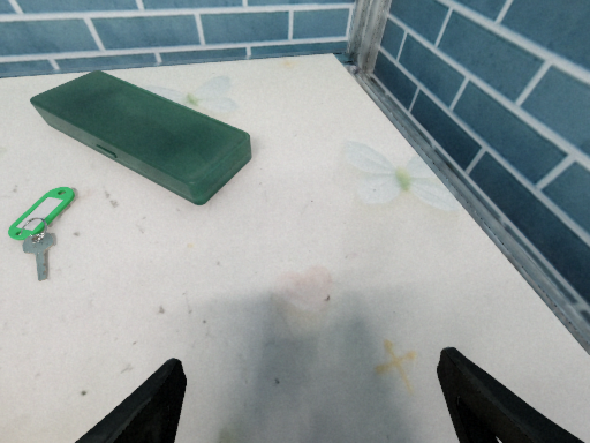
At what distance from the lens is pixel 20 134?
9.55 inches

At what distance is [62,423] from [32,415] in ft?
0.052

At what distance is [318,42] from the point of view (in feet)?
1.305

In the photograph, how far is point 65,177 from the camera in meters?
0.214

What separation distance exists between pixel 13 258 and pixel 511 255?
361 mm

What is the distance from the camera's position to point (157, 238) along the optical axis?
185mm

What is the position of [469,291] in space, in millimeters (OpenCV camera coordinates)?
(116, 46, 173)

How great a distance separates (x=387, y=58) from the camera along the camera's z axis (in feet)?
1.255

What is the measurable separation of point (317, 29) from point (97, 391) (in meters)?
0.466

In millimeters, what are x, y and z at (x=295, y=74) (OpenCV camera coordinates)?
(1, -190, 337)

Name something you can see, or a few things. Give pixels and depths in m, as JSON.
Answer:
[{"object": "key", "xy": [22, 228], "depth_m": 0.178}, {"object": "dark green case", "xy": [168, 152], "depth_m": 0.198}]

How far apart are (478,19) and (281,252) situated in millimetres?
284

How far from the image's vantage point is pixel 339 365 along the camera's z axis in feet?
0.471

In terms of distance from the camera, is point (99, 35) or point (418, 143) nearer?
point (418, 143)

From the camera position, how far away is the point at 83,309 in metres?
0.154

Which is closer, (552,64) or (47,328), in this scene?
(47,328)

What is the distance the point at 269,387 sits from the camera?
136mm

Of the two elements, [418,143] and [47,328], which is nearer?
[47,328]
